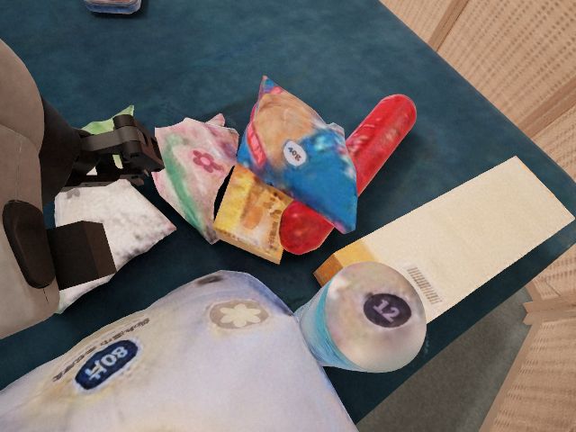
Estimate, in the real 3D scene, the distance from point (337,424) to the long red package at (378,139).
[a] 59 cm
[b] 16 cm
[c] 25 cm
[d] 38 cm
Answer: [c] 25 cm
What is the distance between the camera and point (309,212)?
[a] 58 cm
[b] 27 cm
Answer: [b] 27 cm
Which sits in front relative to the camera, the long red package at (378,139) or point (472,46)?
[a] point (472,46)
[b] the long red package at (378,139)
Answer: [b] the long red package at (378,139)
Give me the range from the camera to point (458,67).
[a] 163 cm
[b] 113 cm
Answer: [b] 113 cm
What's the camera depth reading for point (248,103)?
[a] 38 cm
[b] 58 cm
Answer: [a] 38 cm
